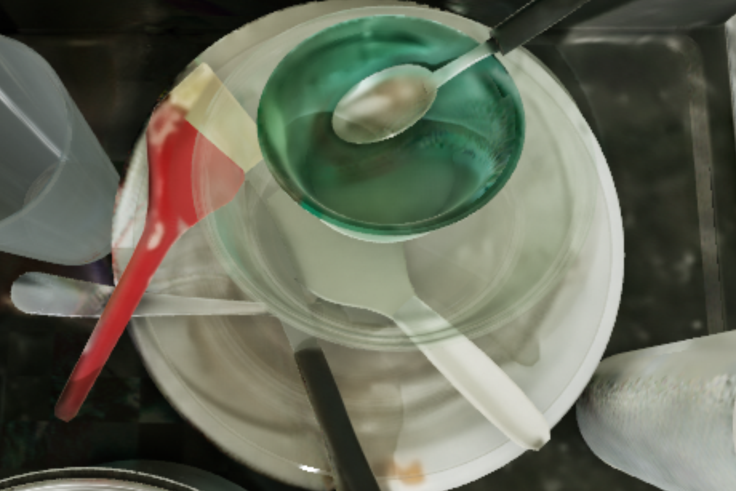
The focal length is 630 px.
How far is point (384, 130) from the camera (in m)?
0.323
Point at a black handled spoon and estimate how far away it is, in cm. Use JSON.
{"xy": [380, 114], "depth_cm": 32.7}
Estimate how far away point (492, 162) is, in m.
0.286
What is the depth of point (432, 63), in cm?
31.4
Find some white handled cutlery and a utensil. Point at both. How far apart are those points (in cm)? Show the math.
White handled cutlery: at (490, 383), depth: about 29.3 cm
Utensil: at (39, 298), depth: about 29.8 cm
Difference across the image: about 21.4 cm
Depth difference = 29.8 - 29.3 = 0.5 cm
Straight-line distance = sqrt(difference across the image^2 + depth difference^2) = sqrt(21.4^2 + 0.5^2) = 21.4 cm
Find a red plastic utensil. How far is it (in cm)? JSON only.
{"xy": [172, 207], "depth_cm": 30.2}
